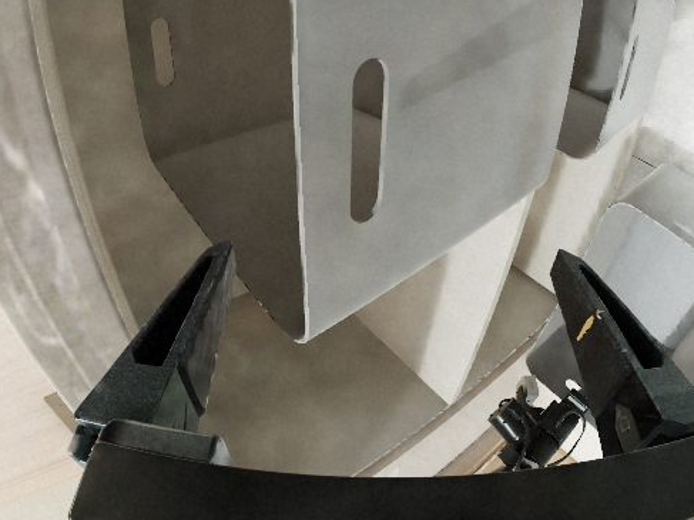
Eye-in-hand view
Question: Let me know whether the gray bin at (376, 17) is farther from the camera than 70 mm.
Answer: yes

Question: The surface at (198, 193) — depth? [mm]
Answer: 395

Question: Need to know how much deeper the surface at (361, 271) is than the surface at (23, 96). [mm]
Answer: 157

Question: Which would the camera see as farther away: the surface at (364, 445) or the surface at (661, 428)?
Answer: surface at (364, 445)

Question: The surface at (651, 433) closer than the surface at (405, 395)?
Answer: yes

